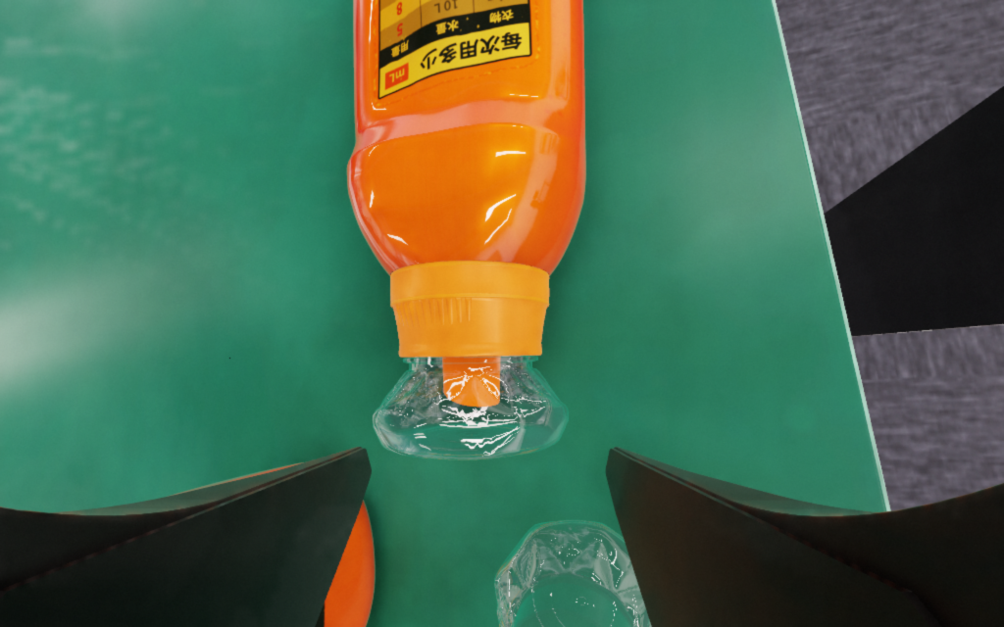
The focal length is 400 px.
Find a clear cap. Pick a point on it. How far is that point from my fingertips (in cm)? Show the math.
Where the fingertips would meet: at (487, 458), depth ≈ 12.5 cm
Clear cap: at (411, 417), depth ≈ 11.3 cm
Ahead = object depth − fingertip depth = 11.3 − 12.5 = -1.2 cm
Right of the fingertips ≈ -2.1 cm
Down from the fingertips ≈ -1.6 cm
Straight-line distance = √(ahead² + right² + down²) = √((-1.2)² + (-2.1)² + (-1.6)²) = 2.9 cm
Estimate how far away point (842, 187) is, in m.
0.777
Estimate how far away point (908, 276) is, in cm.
33.4
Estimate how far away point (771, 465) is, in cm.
14.1
